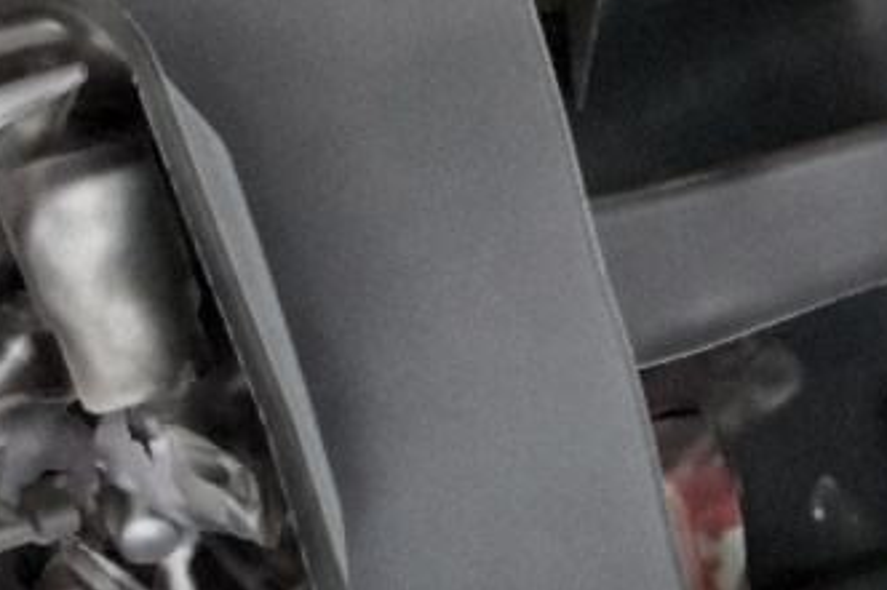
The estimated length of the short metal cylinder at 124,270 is 37 mm.
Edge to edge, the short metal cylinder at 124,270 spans 22 mm.
